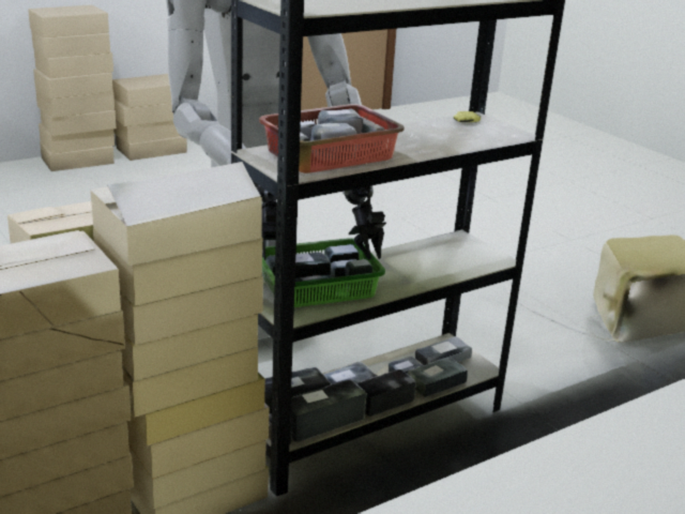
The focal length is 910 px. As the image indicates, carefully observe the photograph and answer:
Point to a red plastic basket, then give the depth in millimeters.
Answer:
(368,114), 2605 millimeters

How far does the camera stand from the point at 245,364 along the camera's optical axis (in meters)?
2.47

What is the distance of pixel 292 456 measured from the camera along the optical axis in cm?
270.7

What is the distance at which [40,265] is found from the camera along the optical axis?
2.13 m

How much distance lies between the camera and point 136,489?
2.62m

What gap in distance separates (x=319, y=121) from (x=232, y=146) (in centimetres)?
25.3

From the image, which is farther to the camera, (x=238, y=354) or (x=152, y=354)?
(x=238, y=354)

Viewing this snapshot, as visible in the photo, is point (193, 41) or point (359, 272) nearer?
point (359, 272)

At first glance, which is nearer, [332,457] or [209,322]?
[209,322]

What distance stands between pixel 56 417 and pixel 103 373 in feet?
0.49

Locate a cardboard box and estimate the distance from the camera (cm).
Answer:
(211, 205), 221.2 cm

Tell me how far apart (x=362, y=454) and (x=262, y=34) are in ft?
4.58

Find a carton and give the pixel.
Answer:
[85, 286]

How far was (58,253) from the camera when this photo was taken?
2.18 meters

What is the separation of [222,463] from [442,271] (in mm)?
895

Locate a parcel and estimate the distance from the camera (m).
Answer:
(341, 410), 2.756 m

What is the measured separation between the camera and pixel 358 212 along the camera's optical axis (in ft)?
9.03

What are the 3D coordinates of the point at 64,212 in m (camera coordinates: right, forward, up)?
(-0.737, 2.426, 0.118)

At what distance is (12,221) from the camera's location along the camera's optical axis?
238.1cm

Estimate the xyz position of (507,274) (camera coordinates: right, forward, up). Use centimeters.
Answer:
(53.0, 292.8, -5.7)

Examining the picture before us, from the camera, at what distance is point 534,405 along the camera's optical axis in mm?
3232

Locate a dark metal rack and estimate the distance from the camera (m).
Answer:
[439,280], 2.812 m
